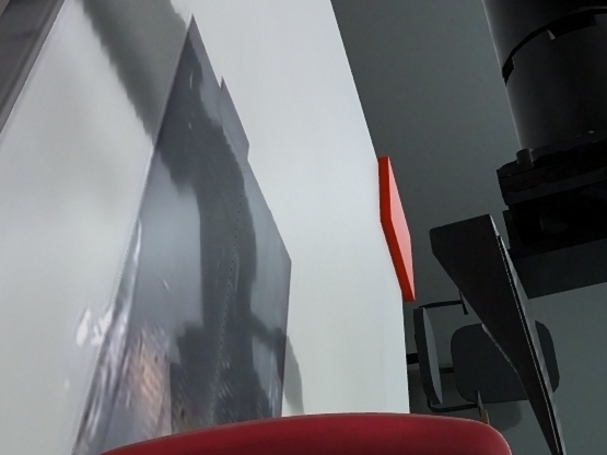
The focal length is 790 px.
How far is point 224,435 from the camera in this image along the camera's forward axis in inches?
5.37

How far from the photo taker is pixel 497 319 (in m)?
0.241

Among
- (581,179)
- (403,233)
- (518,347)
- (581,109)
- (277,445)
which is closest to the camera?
(277,445)

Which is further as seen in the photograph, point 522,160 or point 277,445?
point 522,160

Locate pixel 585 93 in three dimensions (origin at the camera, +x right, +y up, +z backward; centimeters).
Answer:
(9.9, 4.7, -28.2)

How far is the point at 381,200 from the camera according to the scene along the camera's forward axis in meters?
0.977

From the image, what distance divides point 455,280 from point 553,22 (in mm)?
114

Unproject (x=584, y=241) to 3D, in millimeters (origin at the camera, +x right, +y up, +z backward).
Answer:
(103, -5, -292)

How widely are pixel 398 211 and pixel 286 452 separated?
92.2cm

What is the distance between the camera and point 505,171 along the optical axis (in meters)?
0.266

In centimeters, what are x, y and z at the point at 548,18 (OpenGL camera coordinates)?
(9.1, 7.8, -30.0)

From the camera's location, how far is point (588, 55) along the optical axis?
0.287 metres

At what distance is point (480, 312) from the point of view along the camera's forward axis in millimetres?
244

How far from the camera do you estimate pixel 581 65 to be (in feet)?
0.940

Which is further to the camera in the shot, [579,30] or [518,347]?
[579,30]

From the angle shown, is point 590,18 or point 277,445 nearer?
point 277,445

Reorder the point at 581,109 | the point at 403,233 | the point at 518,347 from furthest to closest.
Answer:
the point at 403,233
the point at 581,109
the point at 518,347

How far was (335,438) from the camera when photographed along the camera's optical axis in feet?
0.438

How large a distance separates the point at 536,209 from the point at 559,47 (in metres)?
0.059

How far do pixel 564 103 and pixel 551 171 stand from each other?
3.8 centimetres

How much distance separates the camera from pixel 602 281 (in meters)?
0.331

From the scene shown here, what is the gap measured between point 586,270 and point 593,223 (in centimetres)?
2.1
